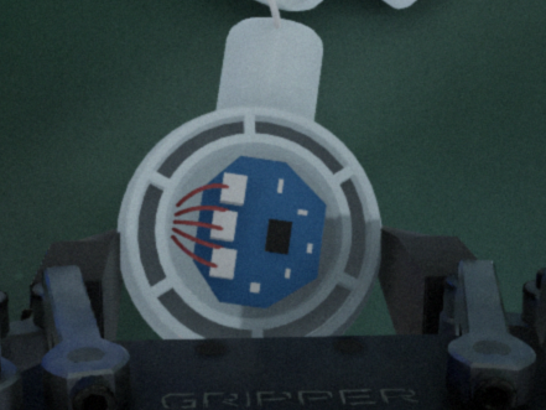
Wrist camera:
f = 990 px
is the camera less than 10 centimeters away from point x=47, y=331 no
Determine whether point x=86, y=278 or the white housing at x=271, y=226 is closer to the camera. Reply in plain English. Closer: point x=86, y=278
Which is nearer to the camera, would you say: point x=107, y=366 or point x=270, y=175? Reply in plain English. Point x=107, y=366 is nearer the lens.
Give the depth of point x=300, y=317 relative to the camera. Reply in plain English. The camera is 20.8 centimeters from point x=300, y=317.
what depth is point x=492, y=375 at
Reply in plain English. It's 12.1 centimeters away.
Please report the distance between the lens and point x=86, y=247. Reply in plain English. 19.5 centimeters, roughly.
